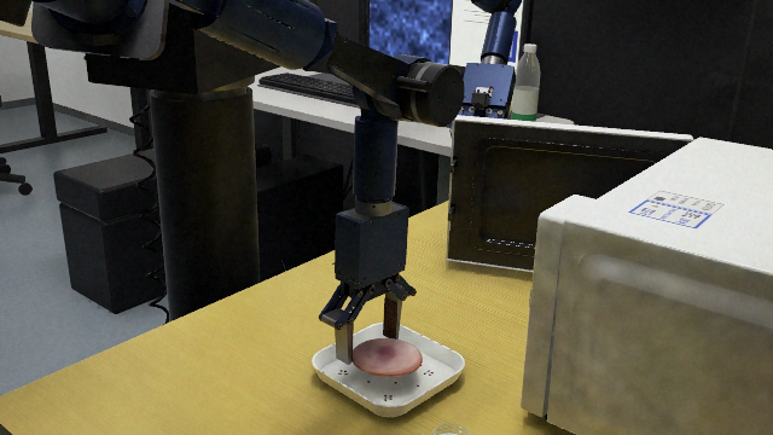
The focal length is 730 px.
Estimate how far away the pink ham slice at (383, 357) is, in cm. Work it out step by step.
Real size: about 8.4 cm
Endpoints: (352, 357), (422, 357)
Apparent size = 422 - 352 = 70 px
Depth = focal length * real size / apparent size = 730 * 8.4 / 70 = 87.6 cm
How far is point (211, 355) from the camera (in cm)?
94.0
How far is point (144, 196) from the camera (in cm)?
239.4
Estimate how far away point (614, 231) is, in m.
0.693
